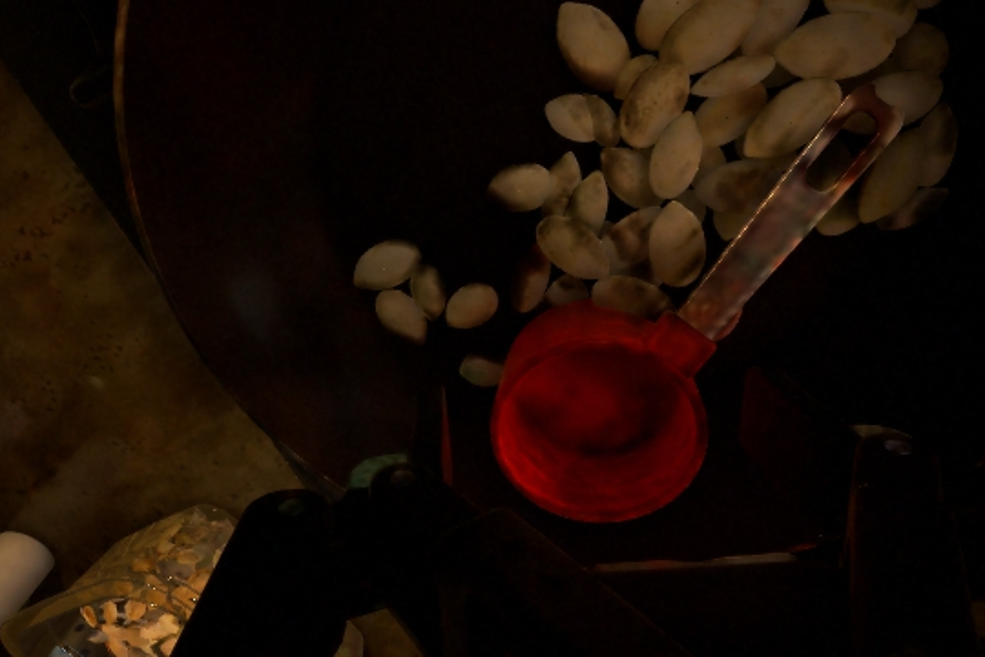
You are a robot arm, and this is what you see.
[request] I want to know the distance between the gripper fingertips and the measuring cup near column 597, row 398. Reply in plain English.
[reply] The gap between the jaw tips and the measuring cup near column 597, row 398 is about 2.3 centimetres.
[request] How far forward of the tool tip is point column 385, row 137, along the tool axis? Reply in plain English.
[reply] In the pointing direction, the distance still to close between the jaws and point column 385, row 137 is 2.2 centimetres.
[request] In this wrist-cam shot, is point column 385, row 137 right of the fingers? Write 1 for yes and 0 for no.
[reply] 0
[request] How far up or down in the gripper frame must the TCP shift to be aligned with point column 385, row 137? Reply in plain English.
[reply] From the hand camera's perspective, point column 385, row 137 is offset from the gripper centerline by 6.3 centimetres up.
